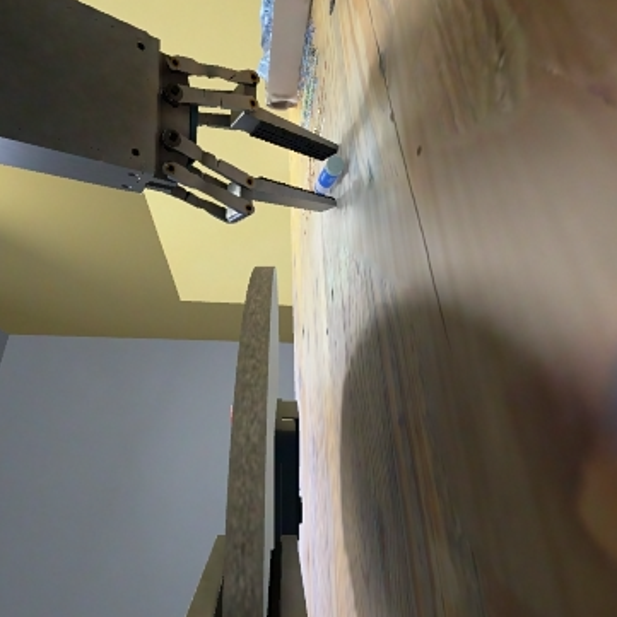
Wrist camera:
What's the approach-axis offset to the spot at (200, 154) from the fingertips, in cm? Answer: 12.5
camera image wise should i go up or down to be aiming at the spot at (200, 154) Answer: up
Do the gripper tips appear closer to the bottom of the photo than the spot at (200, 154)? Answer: yes
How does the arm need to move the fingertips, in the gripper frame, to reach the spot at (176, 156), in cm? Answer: 5.9 left, then 17.3 up, then 12.0 forward
